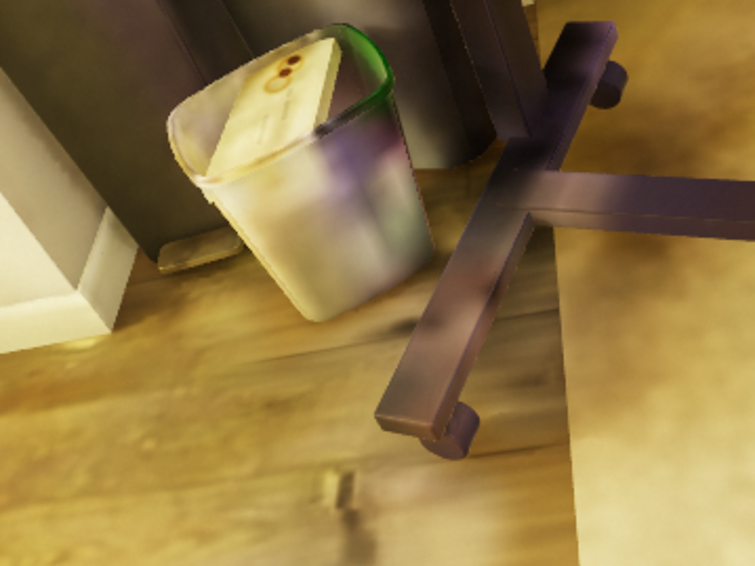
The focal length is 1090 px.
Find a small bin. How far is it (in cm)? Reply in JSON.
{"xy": [318, 226], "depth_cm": 126.6}
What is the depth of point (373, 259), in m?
1.333
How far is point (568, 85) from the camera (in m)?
1.369
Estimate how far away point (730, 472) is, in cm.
104.6
